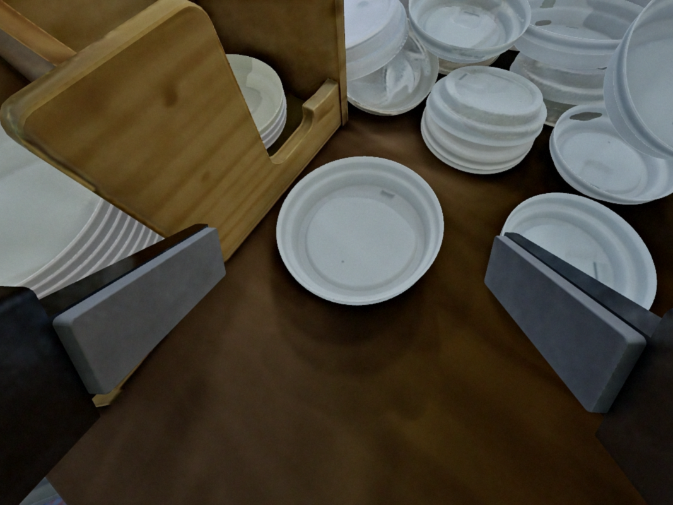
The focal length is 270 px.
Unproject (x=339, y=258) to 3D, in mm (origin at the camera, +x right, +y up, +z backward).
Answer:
(3, -4, -155)

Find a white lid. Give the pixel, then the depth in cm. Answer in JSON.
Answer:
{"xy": [493, 96], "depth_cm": 17.0}

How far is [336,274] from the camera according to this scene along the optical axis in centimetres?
15.2

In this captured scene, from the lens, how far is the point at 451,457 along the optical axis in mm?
124

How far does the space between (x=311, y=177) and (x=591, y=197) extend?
7.37 inches

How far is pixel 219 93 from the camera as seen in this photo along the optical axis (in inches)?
4.33

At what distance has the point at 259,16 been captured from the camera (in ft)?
0.557

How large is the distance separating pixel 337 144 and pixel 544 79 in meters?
0.154

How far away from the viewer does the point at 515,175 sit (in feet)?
0.589

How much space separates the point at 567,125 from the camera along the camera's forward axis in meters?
0.183

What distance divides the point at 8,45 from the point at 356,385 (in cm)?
20.0

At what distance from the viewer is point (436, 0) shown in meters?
0.198

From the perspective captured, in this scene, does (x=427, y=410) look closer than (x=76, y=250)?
No

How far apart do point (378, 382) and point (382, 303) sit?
0.041 m

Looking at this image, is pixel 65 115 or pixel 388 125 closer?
pixel 65 115

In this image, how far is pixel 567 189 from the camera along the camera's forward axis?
172mm

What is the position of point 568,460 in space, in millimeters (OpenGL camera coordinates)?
(111, -99, -119)

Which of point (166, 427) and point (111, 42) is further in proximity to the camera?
point (166, 427)
